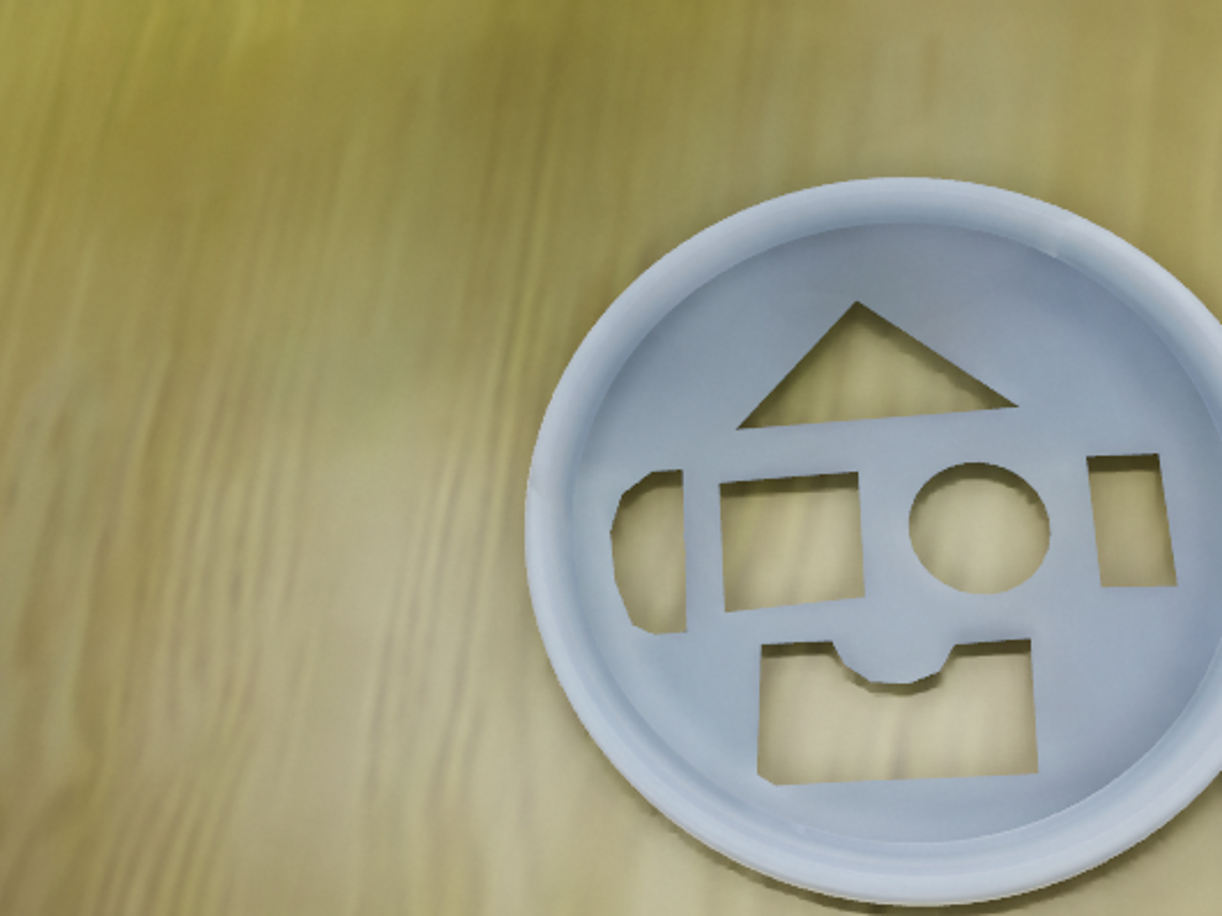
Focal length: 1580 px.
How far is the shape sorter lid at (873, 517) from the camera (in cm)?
41.1
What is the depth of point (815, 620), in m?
0.400
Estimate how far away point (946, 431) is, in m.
0.408
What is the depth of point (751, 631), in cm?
40.2
